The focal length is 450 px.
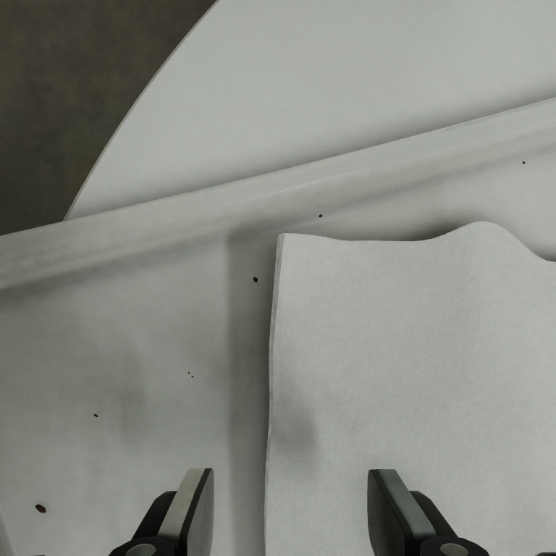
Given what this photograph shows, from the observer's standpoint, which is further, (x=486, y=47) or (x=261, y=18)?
(x=486, y=47)

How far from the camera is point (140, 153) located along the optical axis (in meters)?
0.18

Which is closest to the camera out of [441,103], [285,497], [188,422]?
[285,497]

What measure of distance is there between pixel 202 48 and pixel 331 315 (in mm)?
123

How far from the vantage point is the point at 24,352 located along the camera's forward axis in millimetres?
168

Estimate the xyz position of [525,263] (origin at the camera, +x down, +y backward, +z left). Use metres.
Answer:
(-0.006, -0.186, -0.101)

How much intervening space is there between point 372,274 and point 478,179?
0.09 metres

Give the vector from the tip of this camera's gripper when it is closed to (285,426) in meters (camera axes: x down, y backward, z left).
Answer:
(-0.012, -0.027, 0.001)

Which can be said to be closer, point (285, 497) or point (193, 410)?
point (285, 497)

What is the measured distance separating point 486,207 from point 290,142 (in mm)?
95

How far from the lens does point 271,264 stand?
18.8cm

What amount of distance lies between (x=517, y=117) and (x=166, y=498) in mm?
187

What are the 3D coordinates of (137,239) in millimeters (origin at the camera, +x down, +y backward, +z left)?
(-13, -158, 49)

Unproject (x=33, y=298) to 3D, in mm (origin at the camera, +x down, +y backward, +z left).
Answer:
(8, -169, 92)

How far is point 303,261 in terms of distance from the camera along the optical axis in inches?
6.03

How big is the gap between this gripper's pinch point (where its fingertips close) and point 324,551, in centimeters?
4.6

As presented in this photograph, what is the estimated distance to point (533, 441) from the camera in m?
0.17

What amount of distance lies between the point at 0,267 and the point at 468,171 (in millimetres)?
192

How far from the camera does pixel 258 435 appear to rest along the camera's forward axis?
0.18 m

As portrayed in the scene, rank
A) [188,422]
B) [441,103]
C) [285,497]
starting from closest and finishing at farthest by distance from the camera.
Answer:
1. [285,497]
2. [188,422]
3. [441,103]

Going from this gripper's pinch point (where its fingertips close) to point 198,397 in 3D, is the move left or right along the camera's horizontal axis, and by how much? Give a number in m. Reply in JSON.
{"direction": "left", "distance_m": 0.036}

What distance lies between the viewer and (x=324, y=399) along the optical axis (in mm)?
158

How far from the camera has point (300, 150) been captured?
195 millimetres

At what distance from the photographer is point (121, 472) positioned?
174 millimetres

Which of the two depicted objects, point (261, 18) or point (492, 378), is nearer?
point (492, 378)

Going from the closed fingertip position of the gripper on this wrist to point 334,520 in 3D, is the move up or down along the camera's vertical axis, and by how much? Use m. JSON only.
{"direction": "down", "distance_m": 0.022}

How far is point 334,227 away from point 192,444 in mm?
106
